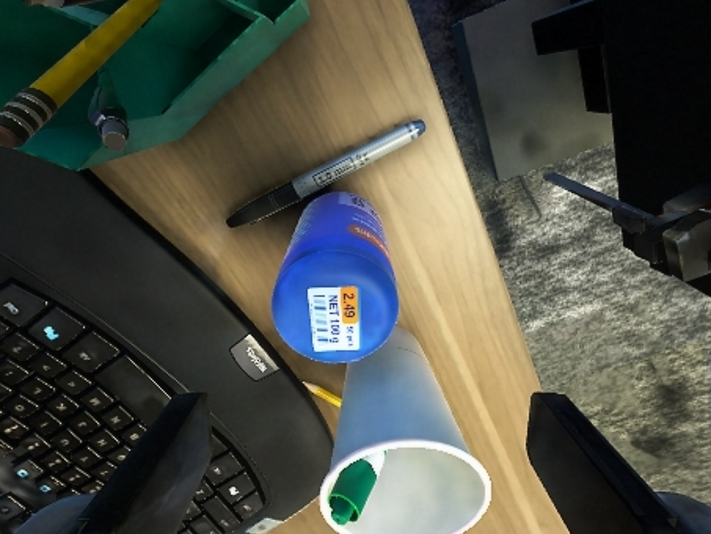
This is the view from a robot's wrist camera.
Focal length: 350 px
Query: Camera-to-yellow pencil at (x=47, y=87) range? Tell me briefly.
Result: 9.0 cm.
Query: delta depth the blue gum bottle at (x=328, y=270) vs the ballpoint pen at (x=107, y=128)? Tell me briefly.
Result: It's 3.6 cm farther away.
Query: which one closer to camera, point (x=300, y=36) or point (x=176, y=181)? Tell me briefly.
Result: Should be point (x=300, y=36).
Query: In this picture, how far from the camera is point (x=233, y=352)? Tell me briefly.
Result: Looks like 25.7 cm.
Query: depth from camera for point (x=107, y=387)
Tell me briefly.
Result: I'd estimate 24.6 cm.
Query: What's the distance from my viewpoint to point (x=218, y=8)? Tell me briefly.
Result: It's about 15.7 cm away.
Query: What depth does the camera see point (x=645, y=167) at? Tell me briefly.
Result: It's roughly 37.9 cm from the lens.
